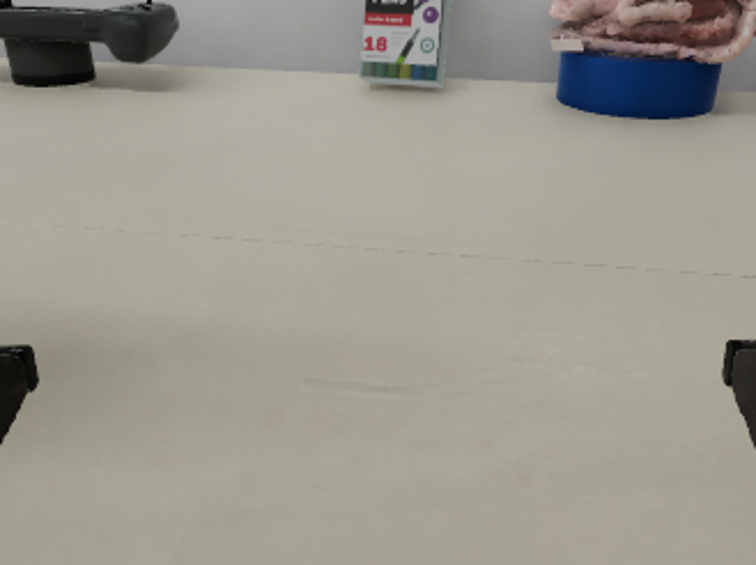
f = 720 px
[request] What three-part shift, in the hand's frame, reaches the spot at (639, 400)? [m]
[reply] right 0.069 m, down 0.064 m, forward 0.107 m
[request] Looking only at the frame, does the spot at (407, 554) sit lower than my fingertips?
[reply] yes
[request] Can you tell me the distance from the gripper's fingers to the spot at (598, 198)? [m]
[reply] about 0.299 m
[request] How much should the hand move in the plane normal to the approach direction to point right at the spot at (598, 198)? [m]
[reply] right 0.095 m, down 0.044 m
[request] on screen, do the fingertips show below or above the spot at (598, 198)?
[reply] below
